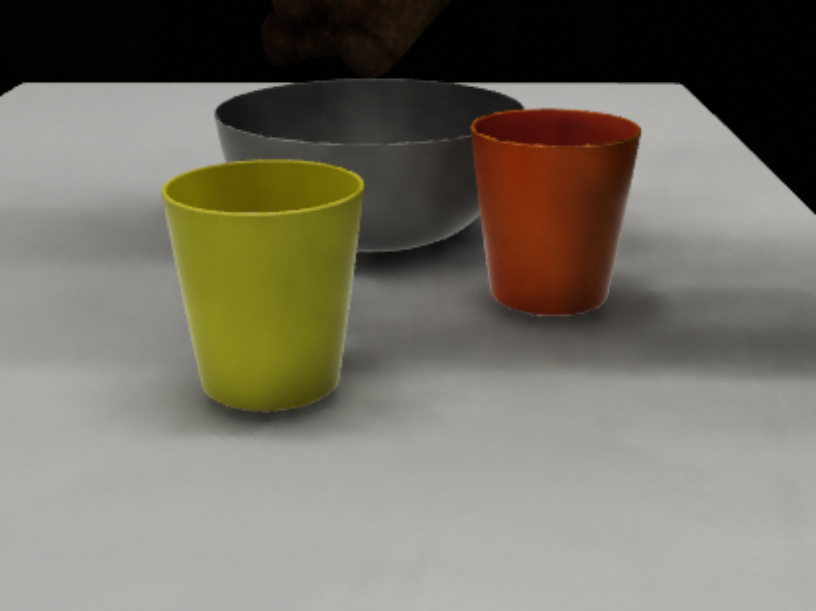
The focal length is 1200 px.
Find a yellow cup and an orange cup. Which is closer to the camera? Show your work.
Yellow cup: pixel (236, 240), depth: about 42.4 cm
Orange cup: pixel (543, 250), depth: about 53.1 cm
Compare the depths: 42.4 < 53.1
Closer to the camera: yellow cup
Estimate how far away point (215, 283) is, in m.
0.43
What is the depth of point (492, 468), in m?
0.42
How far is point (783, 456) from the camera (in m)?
0.42
